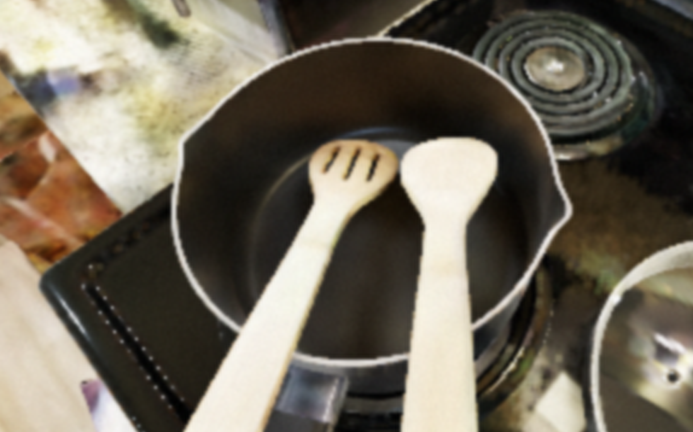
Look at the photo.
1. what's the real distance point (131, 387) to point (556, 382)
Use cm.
roughly 26.4 centimeters
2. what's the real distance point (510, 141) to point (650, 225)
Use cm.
roughly 13.4 centimeters
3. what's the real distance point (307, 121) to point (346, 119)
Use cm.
roughly 3.1 centimeters
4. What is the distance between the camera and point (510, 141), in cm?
roughly 30.1 centimeters
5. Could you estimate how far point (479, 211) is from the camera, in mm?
roughly 334 millimeters
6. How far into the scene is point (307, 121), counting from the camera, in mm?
roughly 359 millimeters
